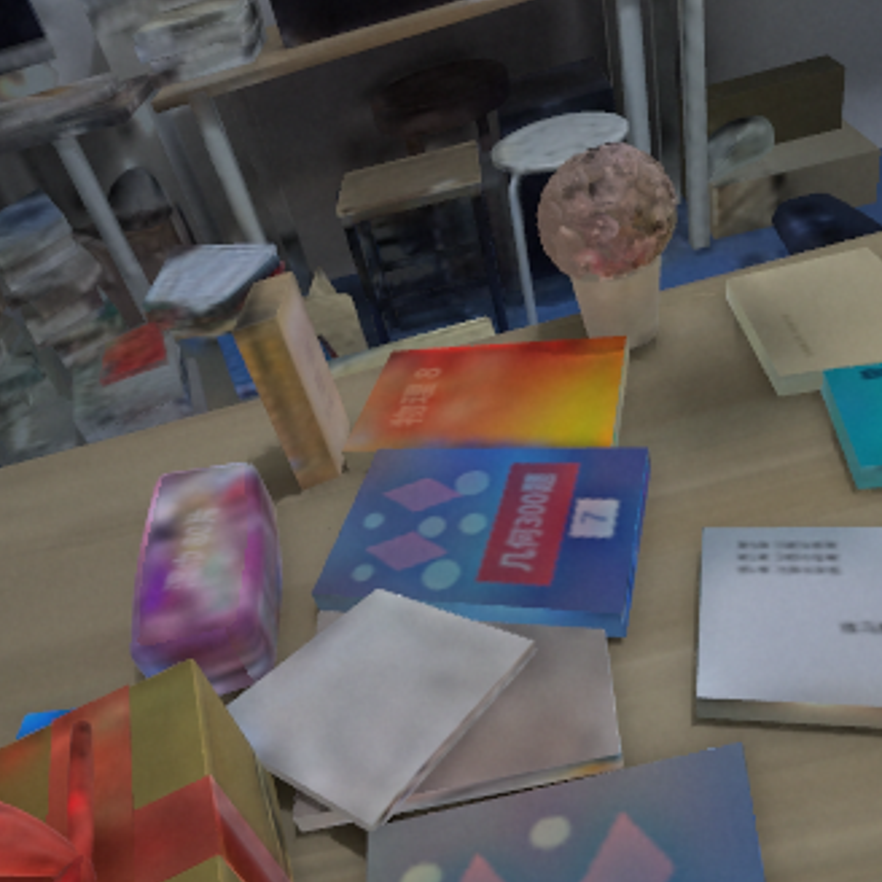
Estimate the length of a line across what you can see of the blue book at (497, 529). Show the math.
Physical span ≈ 22.6 cm
Opposite edges: (346, 516), (639, 543)
Span in the image = √((639 - 346)² + (543 - 516)²) = 294 px
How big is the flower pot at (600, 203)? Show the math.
Physical span ≈ 16.4 cm
Opposite edges: (586, 333), (620, 143)
Span in the image = √((620 - 586)² + (333 - 143)²) = 193 px
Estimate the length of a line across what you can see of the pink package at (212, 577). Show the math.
Physical span ≈ 10.6 cm
Opposite edges: (134, 573), (282, 582)
Span in the image = √((282 - 134)² + (582 - 573)²) = 148 px
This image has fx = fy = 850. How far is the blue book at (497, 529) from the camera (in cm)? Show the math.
Depth = focal length · physical span / span in the image = 850 · 22.6 / 294 = 65.3 cm
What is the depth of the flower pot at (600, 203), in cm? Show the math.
Depth = focal length · physical span / span in the image = 850 · 16.4 / 193 = 72.2 cm
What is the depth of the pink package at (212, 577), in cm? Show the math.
Depth = focal length · physical span / span in the image = 850 · 10.6 / 148 = 60.9 cm
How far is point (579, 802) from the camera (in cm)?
44.7
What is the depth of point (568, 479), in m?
0.64
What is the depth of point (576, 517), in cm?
60.3
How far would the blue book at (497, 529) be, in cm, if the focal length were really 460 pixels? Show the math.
Depth = focal length · physical span / span in the image = 460 · 22.6 / 294 = 35.4 cm
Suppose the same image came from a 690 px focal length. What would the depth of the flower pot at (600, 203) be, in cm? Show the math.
Depth = focal length · physical span / span in the image = 690 · 16.4 / 193 = 58.6 cm
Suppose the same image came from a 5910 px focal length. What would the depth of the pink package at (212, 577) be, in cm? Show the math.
Depth = focal length · physical span / span in the image = 5910 · 10.6 / 148 = 423.3 cm
